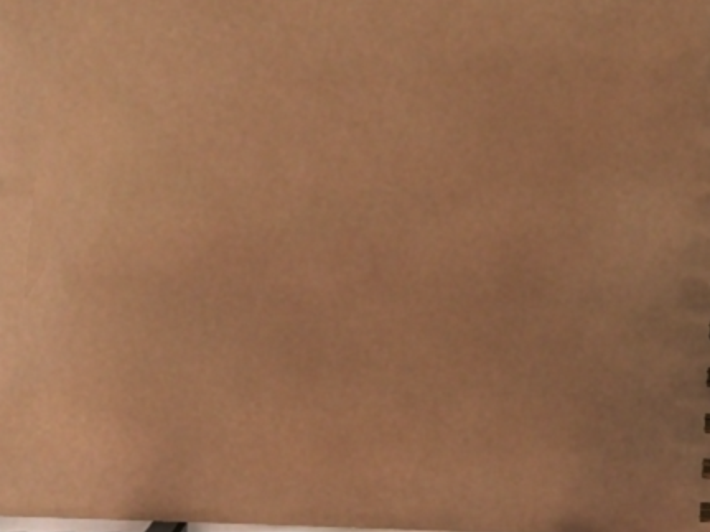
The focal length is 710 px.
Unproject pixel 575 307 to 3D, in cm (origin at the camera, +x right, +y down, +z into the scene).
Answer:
(4.2, 0.8, 13.4)

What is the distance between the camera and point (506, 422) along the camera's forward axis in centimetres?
13.5

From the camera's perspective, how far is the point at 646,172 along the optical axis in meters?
0.134

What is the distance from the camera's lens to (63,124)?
0.439 feet

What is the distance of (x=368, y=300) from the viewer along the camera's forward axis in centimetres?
13.4

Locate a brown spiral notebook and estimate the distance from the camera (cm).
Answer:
(457, 94), 13.4 cm

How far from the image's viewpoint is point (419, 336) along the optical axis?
0.441 ft

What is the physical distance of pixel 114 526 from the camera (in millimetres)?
136

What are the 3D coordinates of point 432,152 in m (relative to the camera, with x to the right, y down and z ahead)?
(0.015, -0.021, 0.134)

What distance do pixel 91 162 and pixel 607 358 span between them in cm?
10.5

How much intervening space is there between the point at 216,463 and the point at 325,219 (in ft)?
0.168

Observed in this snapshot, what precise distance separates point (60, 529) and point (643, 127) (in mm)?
136

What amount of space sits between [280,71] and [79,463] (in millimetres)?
84

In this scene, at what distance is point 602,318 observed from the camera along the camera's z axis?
0.134 metres

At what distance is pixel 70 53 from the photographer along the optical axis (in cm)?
13.4
